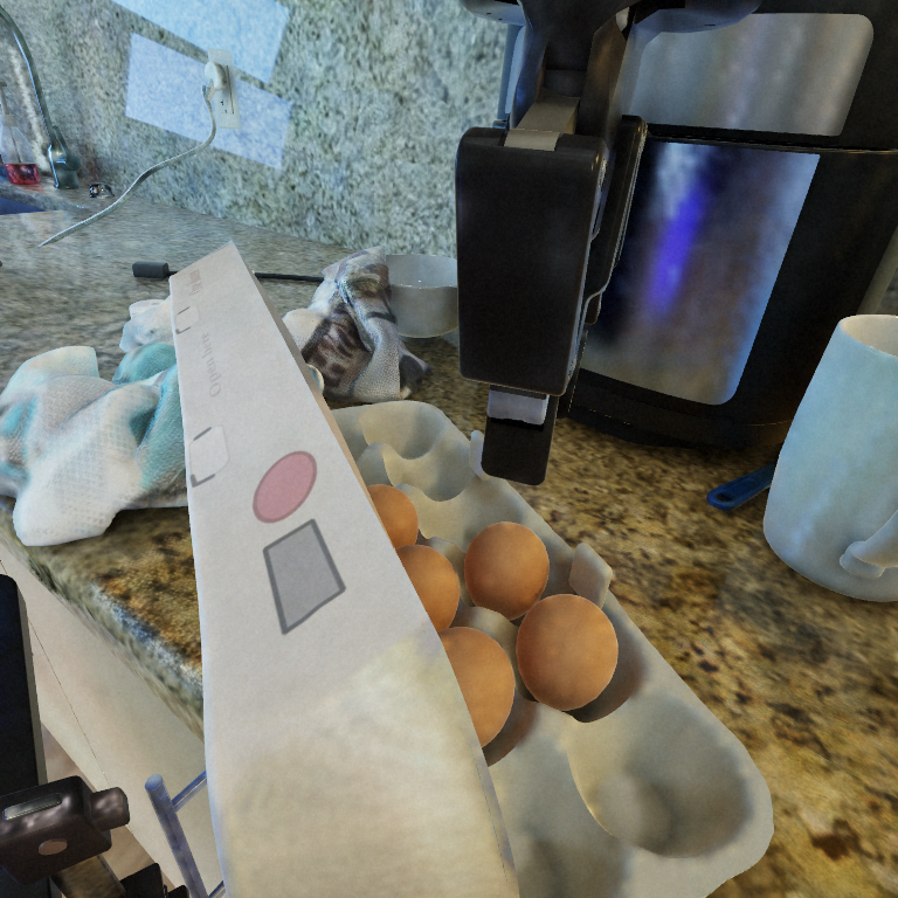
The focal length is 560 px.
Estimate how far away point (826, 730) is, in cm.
21.9
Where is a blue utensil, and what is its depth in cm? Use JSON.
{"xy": [745, 488], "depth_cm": 35.5}
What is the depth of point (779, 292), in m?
0.301
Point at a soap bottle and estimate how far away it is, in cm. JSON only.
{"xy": [23, 157], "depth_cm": 122.3}
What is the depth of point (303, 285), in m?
0.697
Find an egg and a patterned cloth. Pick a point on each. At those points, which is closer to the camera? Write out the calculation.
Egg: at (508, 579), depth ≈ 22.1 cm
Patterned cloth: at (356, 275), depth ≈ 47.2 cm
Depths: 22.1 < 47.2
Closer: egg
